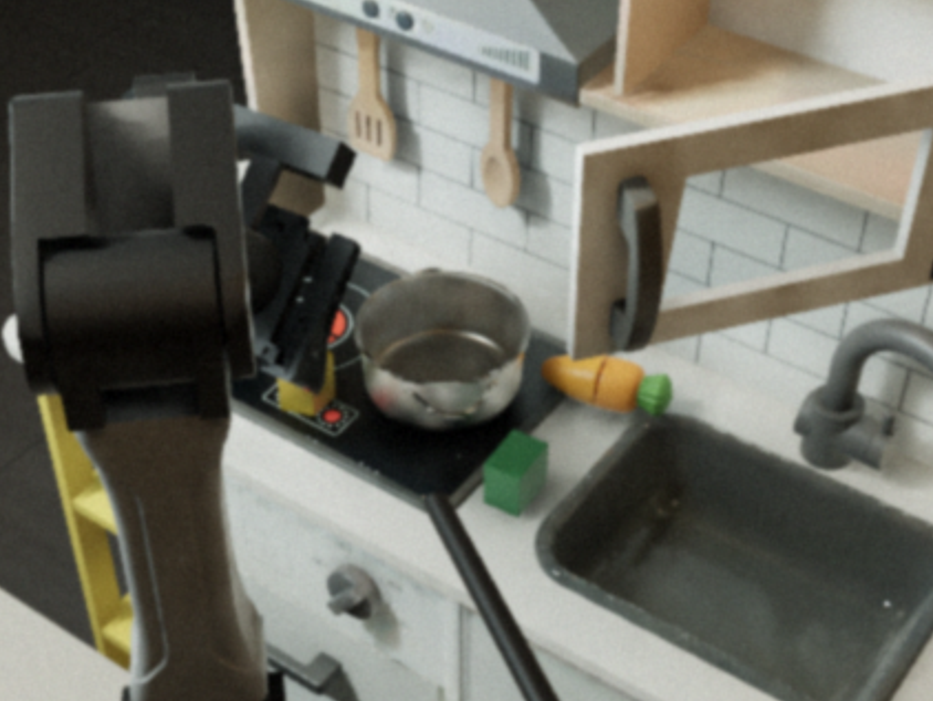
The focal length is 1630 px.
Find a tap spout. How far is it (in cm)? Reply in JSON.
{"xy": [865, 337], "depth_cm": 100.8}
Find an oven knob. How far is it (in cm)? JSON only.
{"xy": [363, 604], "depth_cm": 110.4}
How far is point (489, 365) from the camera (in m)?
1.18
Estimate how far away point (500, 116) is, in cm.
112.2
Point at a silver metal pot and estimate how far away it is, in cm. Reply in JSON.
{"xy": [465, 374], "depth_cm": 116.9}
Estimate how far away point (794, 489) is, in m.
1.09
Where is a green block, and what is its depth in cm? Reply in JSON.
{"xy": [502, 474], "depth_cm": 105.2}
